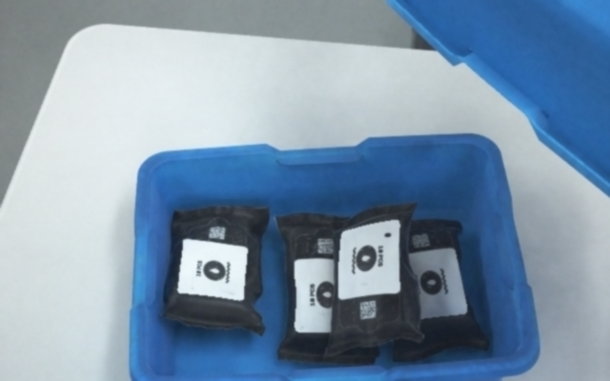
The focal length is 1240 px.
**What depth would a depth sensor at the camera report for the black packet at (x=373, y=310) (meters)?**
Approx. 0.995 meters

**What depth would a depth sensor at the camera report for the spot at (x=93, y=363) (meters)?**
Approx. 1.045 meters

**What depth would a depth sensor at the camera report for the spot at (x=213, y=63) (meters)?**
Approx. 1.256 meters

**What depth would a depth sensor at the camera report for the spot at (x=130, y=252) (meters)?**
Approx. 1.114 meters

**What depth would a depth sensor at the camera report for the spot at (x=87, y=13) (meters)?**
Approx. 2.404 meters

